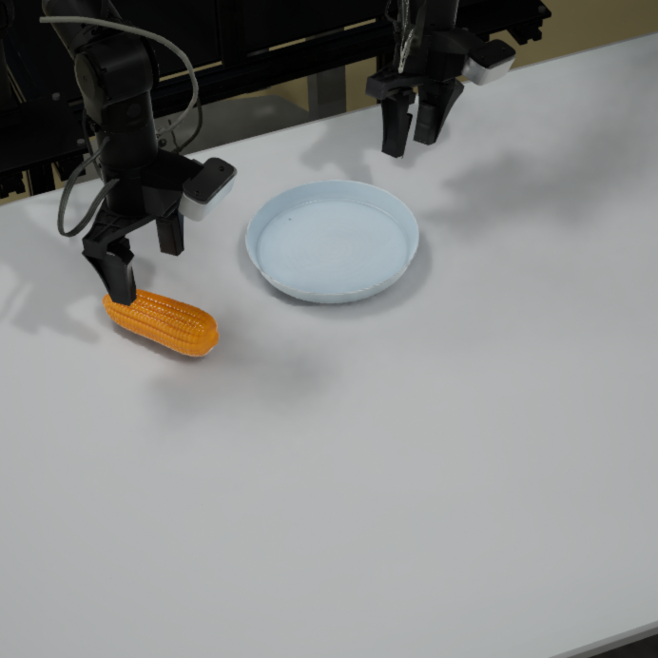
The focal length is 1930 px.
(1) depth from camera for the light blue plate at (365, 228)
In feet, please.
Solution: 6.6
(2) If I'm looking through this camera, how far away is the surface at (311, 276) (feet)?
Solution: 6.5
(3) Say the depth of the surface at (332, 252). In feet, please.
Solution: 6.5
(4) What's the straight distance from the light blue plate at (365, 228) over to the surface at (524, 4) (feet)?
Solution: 1.6
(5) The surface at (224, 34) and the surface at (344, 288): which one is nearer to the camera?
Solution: surface at (344, 288)
